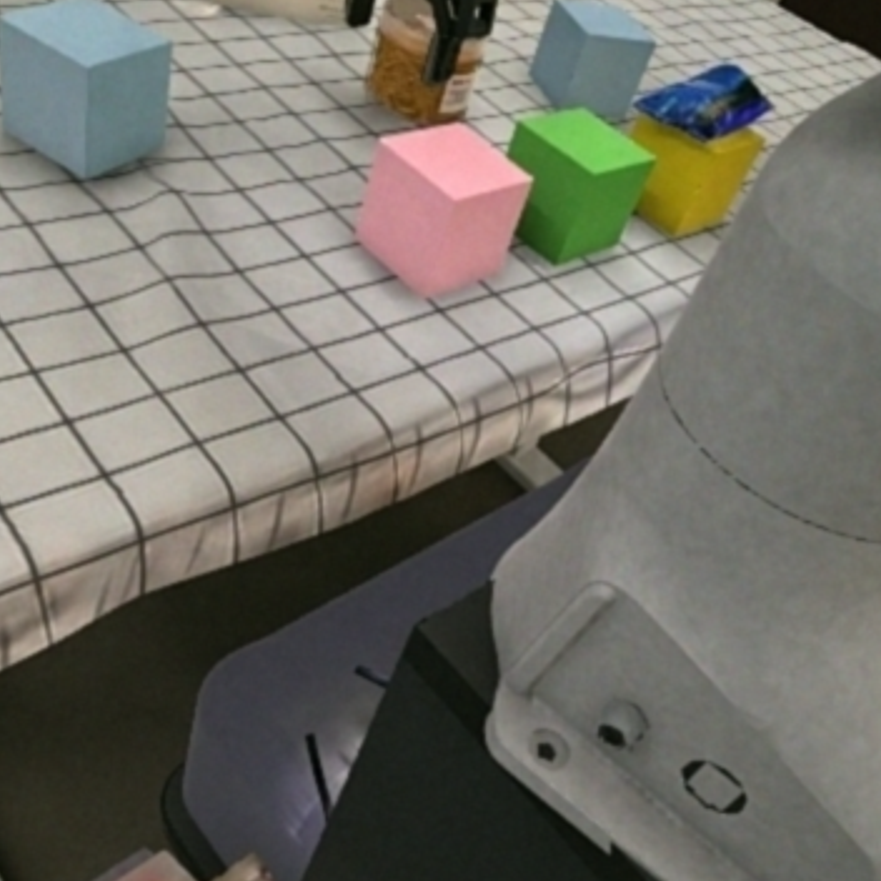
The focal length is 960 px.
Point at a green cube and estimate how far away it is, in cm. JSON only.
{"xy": [571, 176], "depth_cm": 61.7}
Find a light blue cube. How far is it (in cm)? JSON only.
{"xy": [71, 53], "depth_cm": 54.3}
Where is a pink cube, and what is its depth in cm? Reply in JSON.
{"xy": [439, 198], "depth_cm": 54.9}
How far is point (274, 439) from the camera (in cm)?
47.4
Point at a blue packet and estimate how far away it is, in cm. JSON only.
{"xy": [689, 101], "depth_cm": 67.4}
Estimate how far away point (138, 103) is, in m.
0.590
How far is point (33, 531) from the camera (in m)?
0.400
